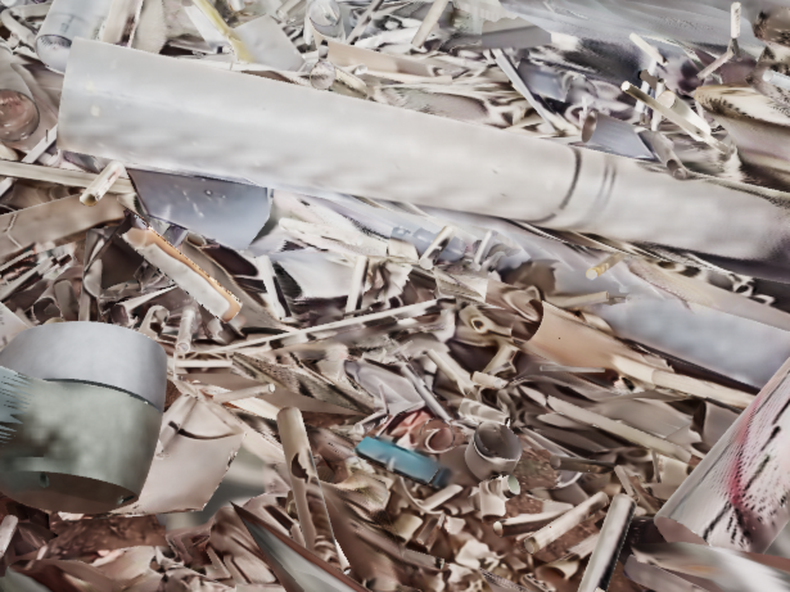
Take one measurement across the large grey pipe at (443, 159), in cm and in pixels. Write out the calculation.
Real span ≈ 17.5 cm
Opposite edges: (431, 218), (452, 119)
Span in the image = √((452 - 431)² + (218 - 119)²) = 101 px
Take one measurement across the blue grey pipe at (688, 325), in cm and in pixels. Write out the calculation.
Real span ≈ 12.0 cm
Opposite edges: (677, 361), (695, 303)
Span in the image = √((695 - 677)² + (361 - 303)²) = 61 px
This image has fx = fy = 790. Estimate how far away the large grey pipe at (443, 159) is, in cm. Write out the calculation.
Distance = focal length × real span / span in the image = 790 × 17.5 / 101 = 136.9 cm
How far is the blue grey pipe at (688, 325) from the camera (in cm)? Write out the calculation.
Distance = focal length × real span / span in the image = 790 × 12.0 / 61 = 155.4 cm
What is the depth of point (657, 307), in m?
1.535
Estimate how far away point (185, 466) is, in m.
1.098
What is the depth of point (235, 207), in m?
1.332
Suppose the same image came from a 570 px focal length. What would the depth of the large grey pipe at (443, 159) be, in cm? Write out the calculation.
Distance = focal length × real span / span in the image = 570 × 17.5 / 101 = 98.8 cm
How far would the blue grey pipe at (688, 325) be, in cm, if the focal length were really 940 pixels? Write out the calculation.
Distance = focal length × real span / span in the image = 940 × 12.0 / 61 = 184.9 cm
